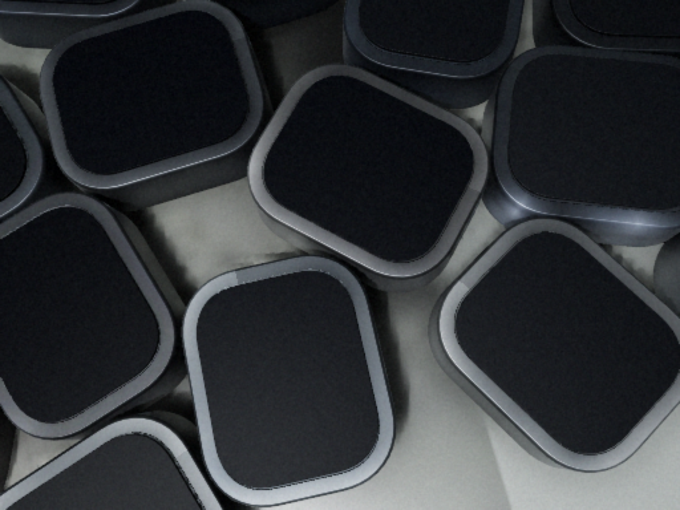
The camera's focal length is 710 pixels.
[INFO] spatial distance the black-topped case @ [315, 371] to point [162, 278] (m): 0.053
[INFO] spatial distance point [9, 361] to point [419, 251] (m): 0.110
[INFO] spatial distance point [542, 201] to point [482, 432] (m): 0.066
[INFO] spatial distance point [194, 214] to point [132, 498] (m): 0.082
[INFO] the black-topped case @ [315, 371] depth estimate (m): 0.181
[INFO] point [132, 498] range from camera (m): 0.176
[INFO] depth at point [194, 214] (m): 0.213
